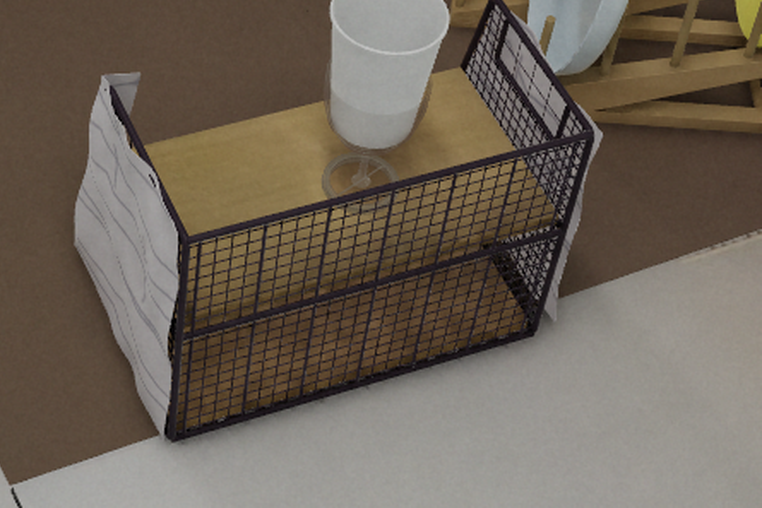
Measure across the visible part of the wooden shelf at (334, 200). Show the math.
Real size ≈ 38.7 cm
Edges: (90, 273), (594, 124)
Size in pixels = √((594 - 90)² + (273 - 124)²) = 526 px
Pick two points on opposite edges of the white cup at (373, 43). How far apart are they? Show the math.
Real size ≈ 7.1 cm
Edges: (332, 43), (439, 43)
Size in pixels = 439 - 332 = 107 px
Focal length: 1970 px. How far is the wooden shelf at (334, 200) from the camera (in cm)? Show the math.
Distance from the camera = focal length × real size / size in pixels = 1970 × 38.7 / 526 = 144.9 cm
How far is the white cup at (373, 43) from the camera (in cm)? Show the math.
Distance from the camera = focal length × real size / size in pixels = 1970 × 7.1 / 107 = 130.7 cm
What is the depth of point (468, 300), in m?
1.509
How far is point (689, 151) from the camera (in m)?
1.652
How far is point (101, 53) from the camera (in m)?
1.689
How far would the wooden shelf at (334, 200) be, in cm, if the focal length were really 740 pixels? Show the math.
Distance from the camera = focal length × real size / size in pixels = 740 × 38.7 / 526 = 54.4 cm
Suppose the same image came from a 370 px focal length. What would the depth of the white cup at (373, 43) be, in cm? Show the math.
Distance from the camera = focal length × real size / size in pixels = 370 × 7.1 / 107 = 24.6 cm
